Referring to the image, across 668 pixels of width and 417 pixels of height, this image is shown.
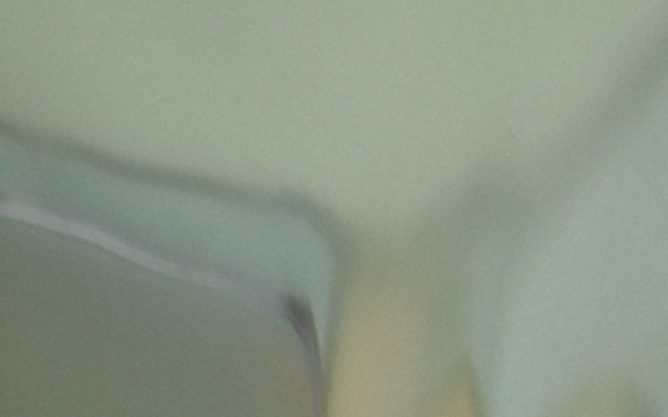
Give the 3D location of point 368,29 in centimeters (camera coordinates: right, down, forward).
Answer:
(0.8, -4.0, 41.2)

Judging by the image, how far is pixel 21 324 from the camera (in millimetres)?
558

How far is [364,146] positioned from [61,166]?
4.11 inches

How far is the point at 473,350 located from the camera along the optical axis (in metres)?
0.44

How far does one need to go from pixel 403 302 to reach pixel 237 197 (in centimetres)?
5.5

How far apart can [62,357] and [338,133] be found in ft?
0.54

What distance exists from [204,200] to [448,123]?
8.4cm

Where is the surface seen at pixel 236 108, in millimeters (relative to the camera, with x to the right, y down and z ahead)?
(-23, -24, 445)

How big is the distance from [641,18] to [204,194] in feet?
0.45

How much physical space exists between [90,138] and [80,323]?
0.264ft

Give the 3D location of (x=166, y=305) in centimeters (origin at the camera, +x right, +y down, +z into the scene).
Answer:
(-4.6, 2.7, 50.7)

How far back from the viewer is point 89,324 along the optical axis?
53.8 cm

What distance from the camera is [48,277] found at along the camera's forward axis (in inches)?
21.02

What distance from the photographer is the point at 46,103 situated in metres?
0.48

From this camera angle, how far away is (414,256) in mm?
430

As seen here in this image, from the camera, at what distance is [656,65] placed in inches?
15.06

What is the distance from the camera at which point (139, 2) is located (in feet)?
1.44

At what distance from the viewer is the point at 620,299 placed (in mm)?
411
